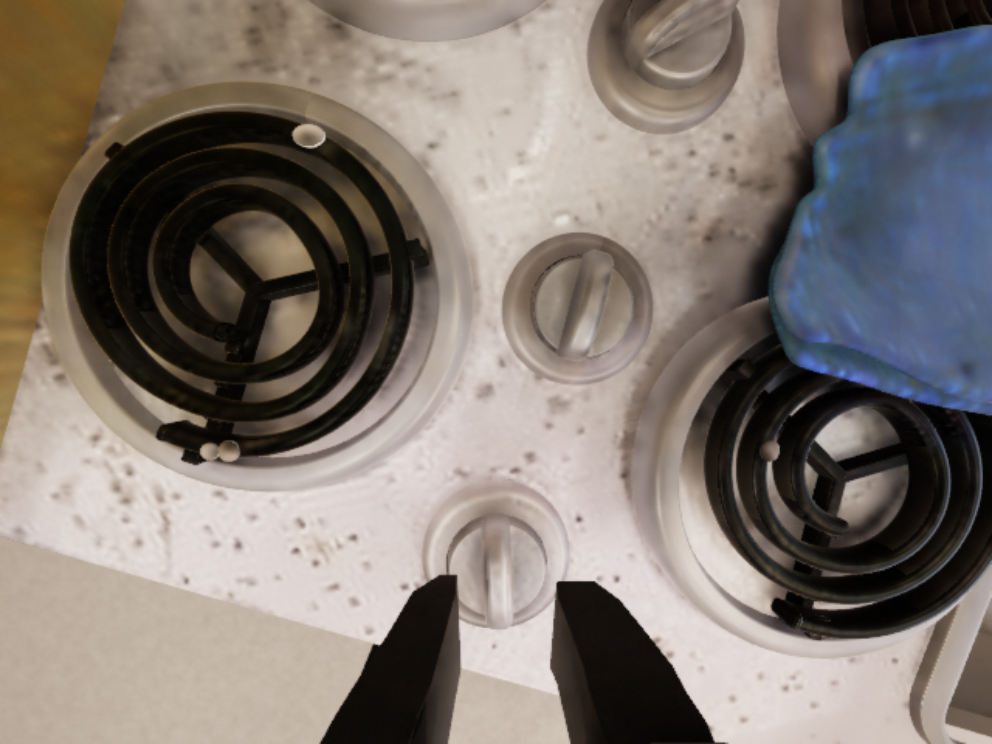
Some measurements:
For the gripper to line up with the stove knob seen at (495, 546), what vertical move in the end effector's frame is needed?
0.9 centimeters up
Does pointing the jaws straight at point (954, 445) require an upward or a downward shift in the gripper camera image?
Up
What is the fingertip distance to point (786, 740)?
About 14.3 centimeters
from the fingertips, is point (743, 709) under 20 centimeters away
Return a boolean.
True
With respect to the gripper, is point (954, 445) located on the left or on the right?
Right
